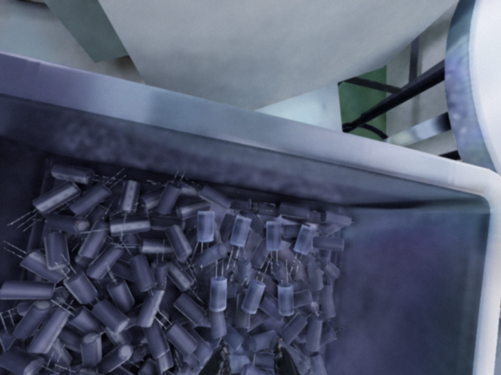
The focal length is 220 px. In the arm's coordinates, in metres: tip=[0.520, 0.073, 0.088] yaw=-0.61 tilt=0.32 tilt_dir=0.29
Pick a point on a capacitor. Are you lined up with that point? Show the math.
Capacitor: pixel (173, 330)
Spot straight below the gripper: (235, 285)
Error right in the picture ≈ -0.050 m
Error up in the picture ≈ -0.026 m
Picture right, in the arm's axes = (cos(yaw), sin(yaw)) = (cos(-0.61), sin(-0.61)) = (0.820, -0.573)
Picture up, in the arm's axes = (-sin(yaw), cos(yaw)) = (0.573, 0.820)
Move = error right × picture right + error up × picture up = -0.050 × (0.820, -0.573) + (-0.026) × (0.573, 0.820) = (-0.056, 0.007) m
Target = tip + move = (0.520, 0.073) + (-0.056, 0.007) = (0.464, 0.080) m
Distance to move = √((-0.056)² + 0.007²) = 0.056 m
Lined up (within 0.02 m)? 0.056 ≥ 0.02, so no
